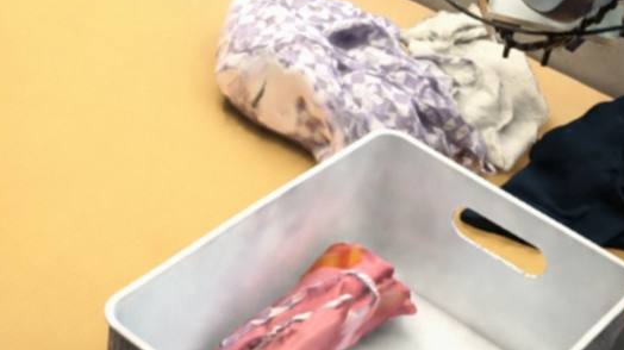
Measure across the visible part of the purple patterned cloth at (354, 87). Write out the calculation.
Actual size ≈ 27.5 cm
Edge pixels: (216, 51), (462, 116)
Apparent size = √((462 - 216)² + (116 - 51)²) = 254 px
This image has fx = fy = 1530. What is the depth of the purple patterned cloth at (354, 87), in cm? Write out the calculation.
Distance from the camera = focal length · actual size / apparent size = 1530 · 27.5 / 254 = 165.6 cm
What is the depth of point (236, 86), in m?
1.64
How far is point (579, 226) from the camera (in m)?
1.61
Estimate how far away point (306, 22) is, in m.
1.70
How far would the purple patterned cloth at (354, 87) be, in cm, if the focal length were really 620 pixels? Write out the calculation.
Distance from the camera = focal length · actual size / apparent size = 620 · 27.5 / 254 = 67.1 cm
